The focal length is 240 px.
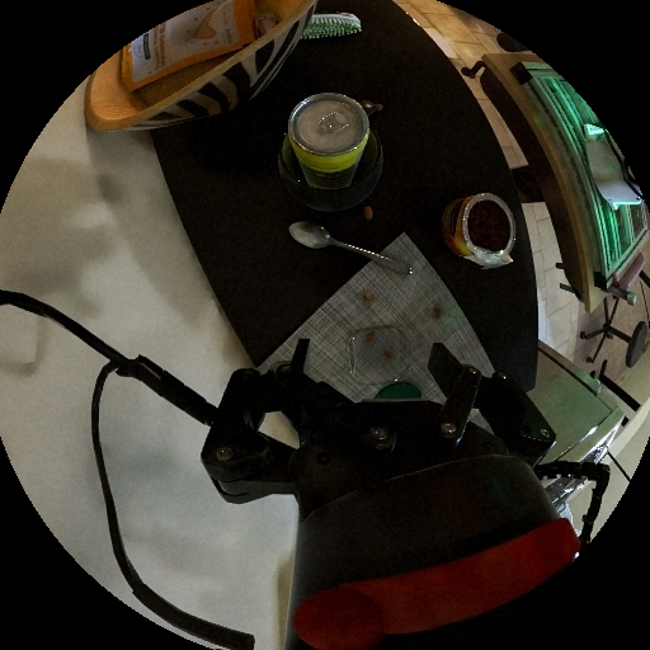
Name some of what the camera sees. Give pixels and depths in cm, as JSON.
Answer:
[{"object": "clear container", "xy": [390, 339], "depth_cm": 33.3}, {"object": "opened food can", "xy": [507, 225], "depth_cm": 22.4}, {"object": "wooden bowl", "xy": [182, 99], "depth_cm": 10.7}, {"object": "silver spoon", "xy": [305, 232], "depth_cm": 27.4}]

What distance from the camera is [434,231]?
0.28 metres

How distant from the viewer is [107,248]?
0.16 meters

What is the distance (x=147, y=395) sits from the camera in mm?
168

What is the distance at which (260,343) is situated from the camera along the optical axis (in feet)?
1.14

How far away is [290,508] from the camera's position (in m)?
0.29

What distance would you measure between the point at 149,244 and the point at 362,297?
28.7cm

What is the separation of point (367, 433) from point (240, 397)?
0.171ft

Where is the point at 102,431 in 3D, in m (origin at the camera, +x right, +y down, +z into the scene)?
(-0.168, 0.080, 0.109)

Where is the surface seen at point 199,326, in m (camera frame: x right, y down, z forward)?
(-0.165, 0.003, 0.282)

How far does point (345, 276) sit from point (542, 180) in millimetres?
504

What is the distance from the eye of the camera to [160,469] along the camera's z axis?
5.70 inches

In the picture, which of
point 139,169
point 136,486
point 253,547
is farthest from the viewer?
point 139,169

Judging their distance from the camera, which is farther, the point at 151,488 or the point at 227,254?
the point at 227,254

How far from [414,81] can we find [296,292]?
1.230 feet

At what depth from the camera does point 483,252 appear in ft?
0.73

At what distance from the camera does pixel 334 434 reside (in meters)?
0.08

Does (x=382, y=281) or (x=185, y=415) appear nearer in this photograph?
(x=185, y=415)
